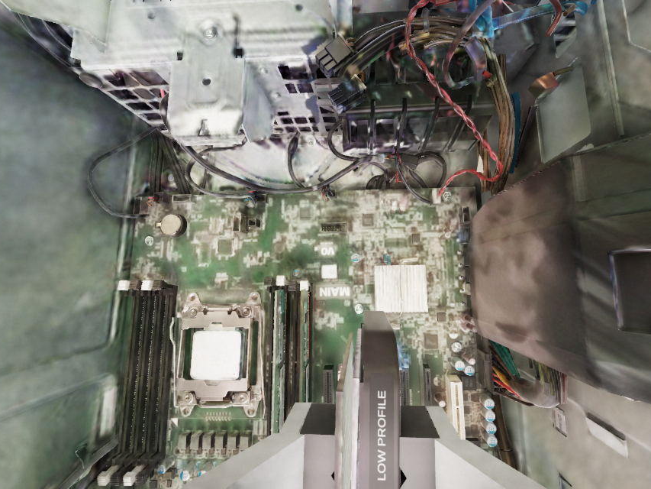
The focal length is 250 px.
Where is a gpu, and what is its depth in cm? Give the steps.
Location: (366, 396)
Edges: (335, 399), (399, 399)
Size in the image = 399 - 335 = 64 px
Physical size ≈ 1.5 cm
Distance from the camera = focal length × physical size / size in the image = 250 × 1.5 / 64 = 5.9 cm
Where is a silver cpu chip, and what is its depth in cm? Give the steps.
Location: (220, 361)
Edges: (215, 384), (220, 322)
Size in the image = √((220 - 215)² + (384 - 322)²) = 62 px
Physical size ≈ 5.1 cm
Distance from the camera = focal length × physical size / size in the image = 250 × 5.1 / 62 = 20.6 cm
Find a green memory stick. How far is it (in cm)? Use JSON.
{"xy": [278, 311], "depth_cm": 19.2}
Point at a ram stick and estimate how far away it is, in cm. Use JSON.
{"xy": [301, 393], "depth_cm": 17.7}
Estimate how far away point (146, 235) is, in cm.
23.1
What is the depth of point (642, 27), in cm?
15.2
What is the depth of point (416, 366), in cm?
20.8
